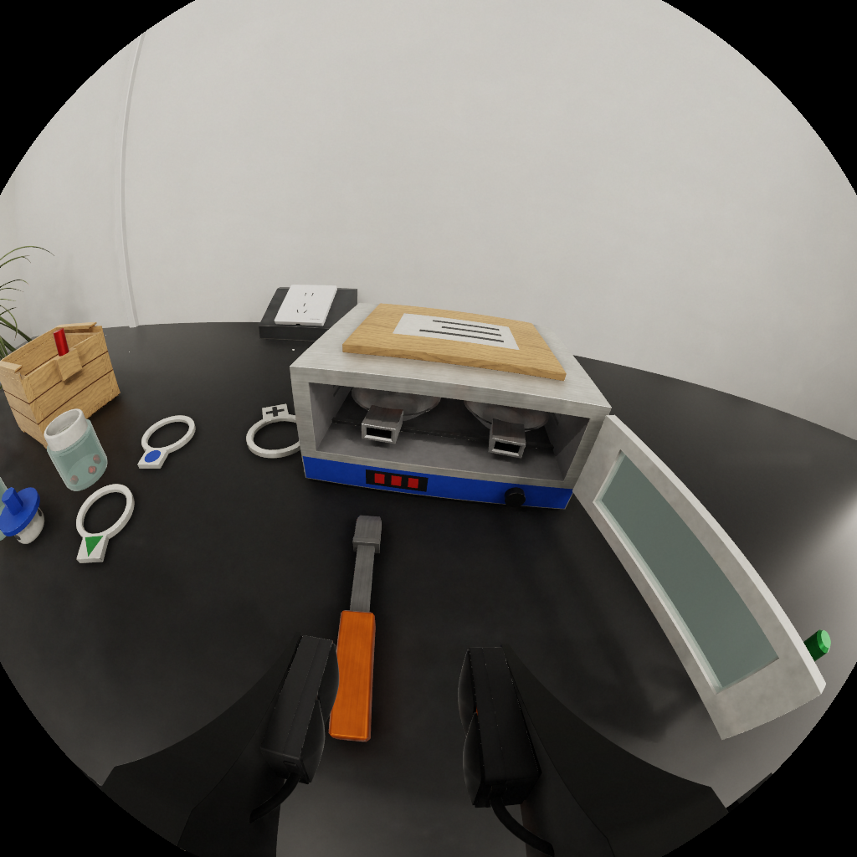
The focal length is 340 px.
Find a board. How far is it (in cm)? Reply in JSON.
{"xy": [443, 343], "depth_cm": 22.4}
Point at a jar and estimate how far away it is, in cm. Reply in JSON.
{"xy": [68, 438], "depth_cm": 16.4}
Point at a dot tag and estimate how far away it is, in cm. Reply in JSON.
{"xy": [159, 457], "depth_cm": 23.2}
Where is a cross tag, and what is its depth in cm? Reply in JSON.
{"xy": [276, 416], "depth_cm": 30.2}
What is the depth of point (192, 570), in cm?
16.3
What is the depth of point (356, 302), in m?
0.525
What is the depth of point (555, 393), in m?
0.193
